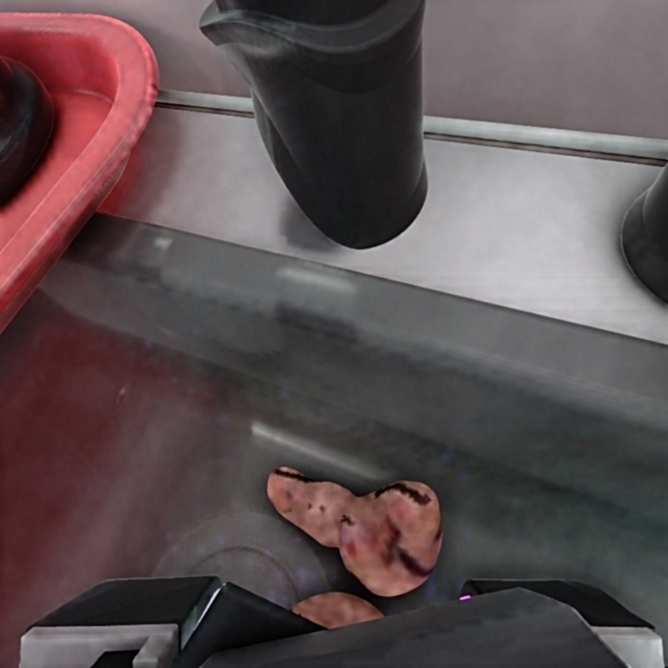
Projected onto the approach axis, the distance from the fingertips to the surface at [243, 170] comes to 0.7 cm.
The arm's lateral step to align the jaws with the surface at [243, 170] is 2.9 cm left.
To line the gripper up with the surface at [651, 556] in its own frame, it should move 8.3 cm right and 1.0 cm up.
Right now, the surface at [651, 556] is 8.4 cm from the gripper tips.
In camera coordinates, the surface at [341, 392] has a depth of 12.1 cm.
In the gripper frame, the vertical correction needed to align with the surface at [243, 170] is 11.8 cm up.
